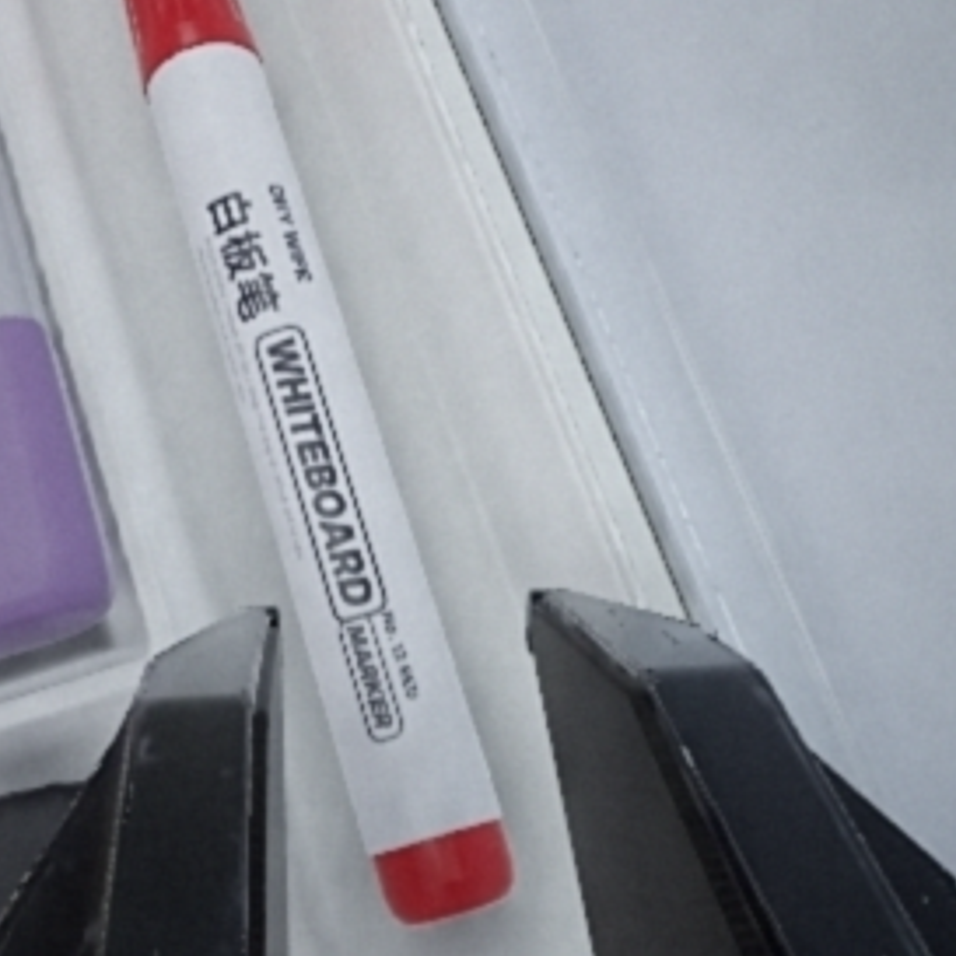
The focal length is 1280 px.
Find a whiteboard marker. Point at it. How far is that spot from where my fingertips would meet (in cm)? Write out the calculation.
Where the fingertips would meet: pixel (403, 622), depth ~ 11.0 cm
Whiteboard marker: pixel (295, 365), depth ~ 14.1 cm
Ahead = object depth - fingertip depth = 14.1 - 11.0 = 3.1 cm
Right of the fingertips ~ -0.9 cm
Down from the fingertips ~ -2.5 cm
Distance = sqrt(ahead**2 + right**2 + down**2) = sqrt(3.1**2 + (-0.9)**2 + (-2.5)**2) = 4.1 cm
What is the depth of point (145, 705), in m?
0.078
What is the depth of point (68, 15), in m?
0.173
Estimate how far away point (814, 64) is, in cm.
13.0
